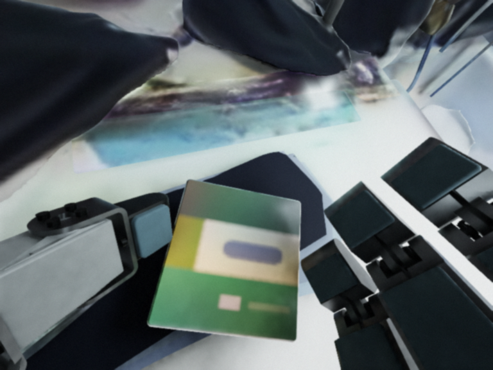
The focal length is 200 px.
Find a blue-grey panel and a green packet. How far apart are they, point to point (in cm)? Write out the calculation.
Blue-grey panel: at (185, 340), depth ~ 13.1 cm
Green packet: at (246, 270), depth ~ 11.4 cm
Difference across the image ~ 6.6 cm
Depth difference = 13.1 - 11.4 = 1.7 cm
Total distance = sqrt(difference across the image**2 + depth difference**2) = sqrt(6.6**2 + 1.7**2) = 6.8 cm
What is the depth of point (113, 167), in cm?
17.2
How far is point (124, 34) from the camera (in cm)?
19.6
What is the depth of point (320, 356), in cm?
14.9
